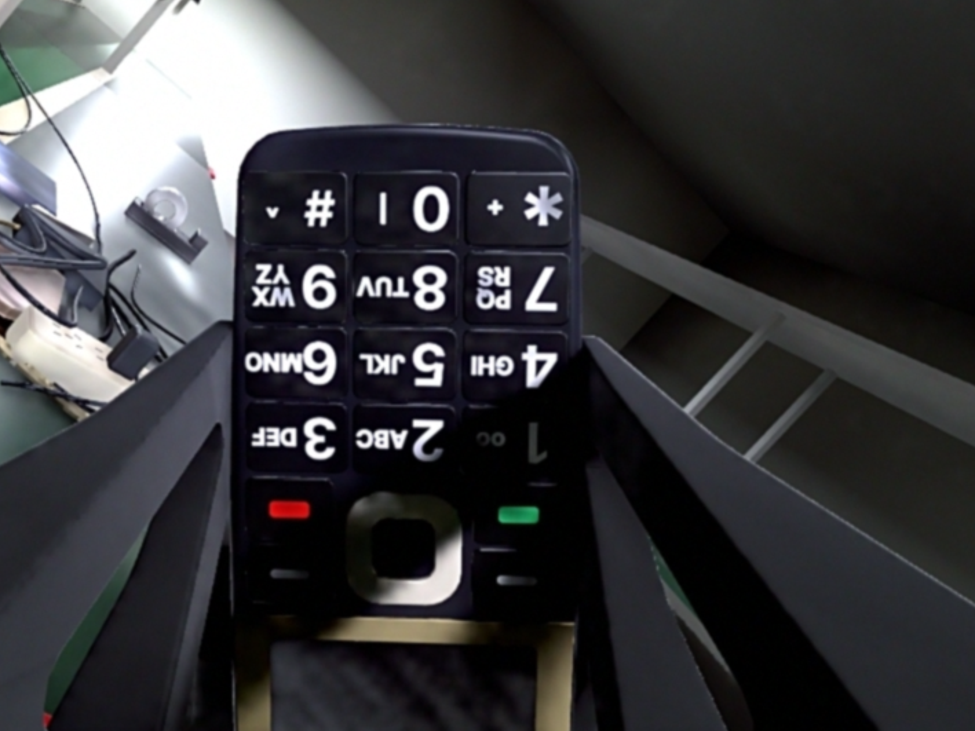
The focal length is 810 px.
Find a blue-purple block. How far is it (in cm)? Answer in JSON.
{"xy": [7, 170], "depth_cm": 85.7}
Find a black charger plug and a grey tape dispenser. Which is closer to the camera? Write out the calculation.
Black charger plug: at (124, 359), depth ≈ 58.5 cm
Grey tape dispenser: at (193, 249), depth ≈ 120.3 cm
Compare the depths: 58.5 < 120.3
Closer: black charger plug
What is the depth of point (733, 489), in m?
0.07
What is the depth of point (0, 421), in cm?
48.5
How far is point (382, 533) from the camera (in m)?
0.11
